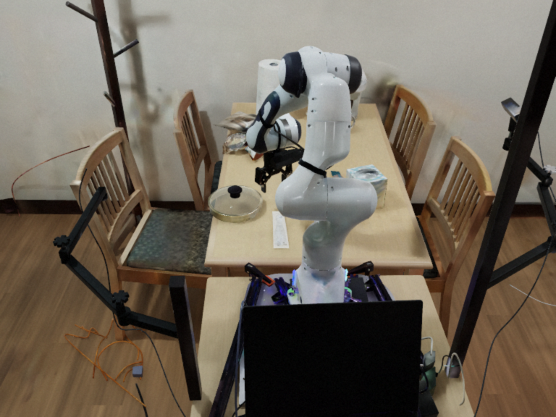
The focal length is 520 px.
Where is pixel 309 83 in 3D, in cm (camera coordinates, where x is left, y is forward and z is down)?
(-7.8, 128.9, -30.7)

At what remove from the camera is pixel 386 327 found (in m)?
1.10

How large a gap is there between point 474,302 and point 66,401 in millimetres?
1751

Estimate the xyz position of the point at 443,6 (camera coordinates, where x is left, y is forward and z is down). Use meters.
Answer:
(-0.793, 2.511, -0.966)

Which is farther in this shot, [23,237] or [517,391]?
[23,237]

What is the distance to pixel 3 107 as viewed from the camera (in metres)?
2.83

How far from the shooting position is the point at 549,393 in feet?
7.31

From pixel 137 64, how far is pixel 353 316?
2.06m

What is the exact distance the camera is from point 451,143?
7.420ft

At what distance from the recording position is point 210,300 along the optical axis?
157.5 cm

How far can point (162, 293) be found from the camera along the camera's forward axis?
8.831 ft

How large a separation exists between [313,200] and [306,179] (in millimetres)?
56

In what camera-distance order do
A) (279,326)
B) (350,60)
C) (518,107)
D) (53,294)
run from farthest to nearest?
(53,294) > (518,107) > (350,60) > (279,326)

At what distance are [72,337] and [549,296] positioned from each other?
7.816 feet

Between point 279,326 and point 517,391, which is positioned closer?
point 279,326

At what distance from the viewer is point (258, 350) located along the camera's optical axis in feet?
3.59

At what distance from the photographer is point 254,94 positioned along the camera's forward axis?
2777mm
